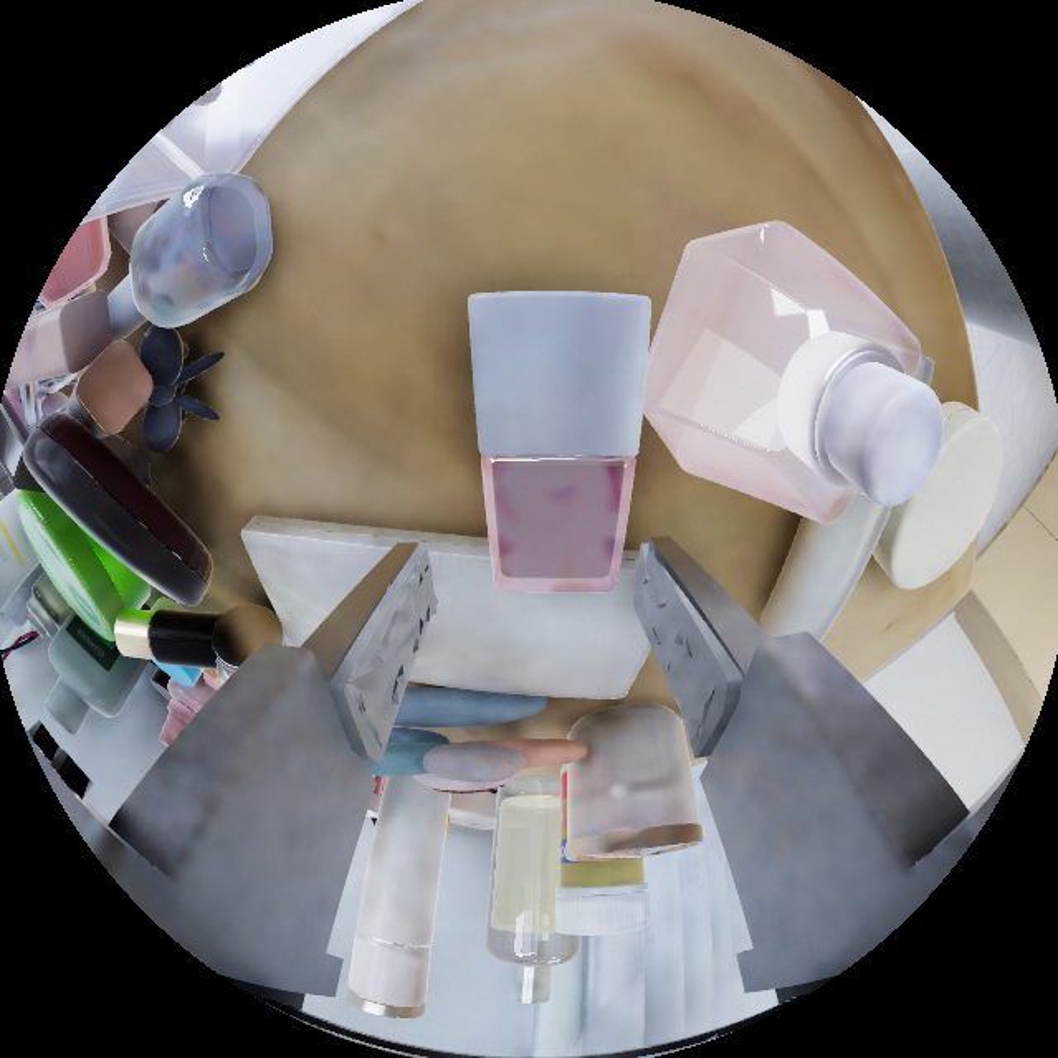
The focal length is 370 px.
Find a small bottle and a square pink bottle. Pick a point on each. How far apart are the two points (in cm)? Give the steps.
Small bottle: pixel (551, 549), depth ≈ 7.4 cm
Square pink bottle: pixel (736, 407), depth ≈ 4.5 cm
Offset in the image plane ≈ 3.2 cm
Depth offset = 7.4 - 4.5 = 2.9 cm
Total distance = √(offset in the image plane² + depth offset²) = √(3.2² + 2.9²) = 4.3 cm
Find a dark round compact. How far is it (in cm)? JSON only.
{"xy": [187, 577], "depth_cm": 8.0}
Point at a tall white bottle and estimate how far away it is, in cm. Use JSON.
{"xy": [424, 830], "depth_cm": 16.2}
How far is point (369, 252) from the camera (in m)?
0.06
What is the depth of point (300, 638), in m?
0.13
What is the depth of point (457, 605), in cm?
10.7
